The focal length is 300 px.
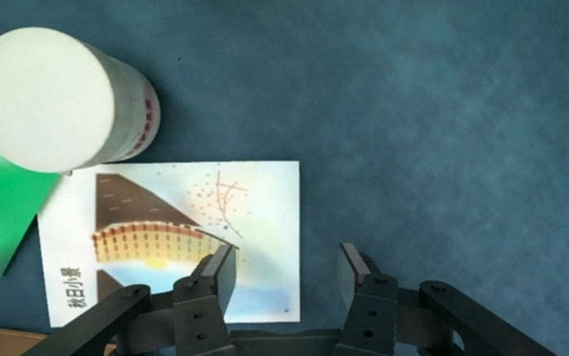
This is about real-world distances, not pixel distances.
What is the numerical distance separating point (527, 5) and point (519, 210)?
10.9 cm

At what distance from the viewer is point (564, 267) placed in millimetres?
171

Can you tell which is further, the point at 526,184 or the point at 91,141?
the point at 526,184

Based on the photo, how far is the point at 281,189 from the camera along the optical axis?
0.540 feet

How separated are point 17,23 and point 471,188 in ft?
0.836

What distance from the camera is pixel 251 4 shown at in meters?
0.154

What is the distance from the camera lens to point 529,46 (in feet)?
0.507

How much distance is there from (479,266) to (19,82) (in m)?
0.236

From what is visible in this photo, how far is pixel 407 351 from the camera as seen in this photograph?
0.180m

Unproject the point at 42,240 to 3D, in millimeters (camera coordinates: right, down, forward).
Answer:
(-133, 34, 171)

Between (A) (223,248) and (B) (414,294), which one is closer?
(B) (414,294)

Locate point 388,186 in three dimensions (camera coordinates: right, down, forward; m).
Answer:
(0.058, 0.005, 0.166)

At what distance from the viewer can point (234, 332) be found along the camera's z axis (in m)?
0.085

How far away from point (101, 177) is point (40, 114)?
0.055m

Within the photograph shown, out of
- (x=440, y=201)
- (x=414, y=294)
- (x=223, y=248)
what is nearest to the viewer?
(x=414, y=294)

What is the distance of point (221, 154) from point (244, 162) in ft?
0.045

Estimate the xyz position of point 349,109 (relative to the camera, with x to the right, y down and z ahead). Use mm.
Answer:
(35, -37, 160)

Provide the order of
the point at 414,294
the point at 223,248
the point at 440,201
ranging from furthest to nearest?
the point at 440,201, the point at 223,248, the point at 414,294

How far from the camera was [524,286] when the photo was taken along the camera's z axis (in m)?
0.173

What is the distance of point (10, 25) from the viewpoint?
15.7 cm

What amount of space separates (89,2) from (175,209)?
114 mm

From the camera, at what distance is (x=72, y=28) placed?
0.157 m

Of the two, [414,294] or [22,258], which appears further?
[22,258]
